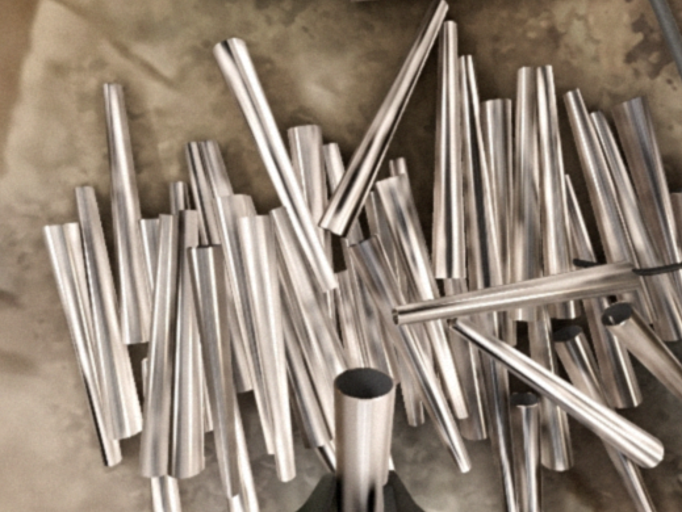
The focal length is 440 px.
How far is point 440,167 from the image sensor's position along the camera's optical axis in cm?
26.3

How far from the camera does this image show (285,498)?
309 mm

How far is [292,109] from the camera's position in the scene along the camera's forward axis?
0.28m

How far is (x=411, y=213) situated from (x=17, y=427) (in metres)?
0.29

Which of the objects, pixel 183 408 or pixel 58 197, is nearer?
pixel 183 408

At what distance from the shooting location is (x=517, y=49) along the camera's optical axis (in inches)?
10.85

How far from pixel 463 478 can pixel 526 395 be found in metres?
0.07

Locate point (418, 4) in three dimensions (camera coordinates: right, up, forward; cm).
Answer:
(4.9, 15.9, 27.4)

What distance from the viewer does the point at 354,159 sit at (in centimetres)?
26.1

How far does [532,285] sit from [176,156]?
23.2 cm

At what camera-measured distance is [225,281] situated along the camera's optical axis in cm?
26.9

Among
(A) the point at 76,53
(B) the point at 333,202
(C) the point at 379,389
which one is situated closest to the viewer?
(C) the point at 379,389

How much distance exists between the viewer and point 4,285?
11.58 inches

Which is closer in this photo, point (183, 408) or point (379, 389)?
point (379, 389)

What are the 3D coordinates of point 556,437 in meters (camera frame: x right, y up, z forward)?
(0.142, -0.120, 0.282)

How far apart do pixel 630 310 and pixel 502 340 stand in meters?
0.08

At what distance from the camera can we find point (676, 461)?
0.30 metres
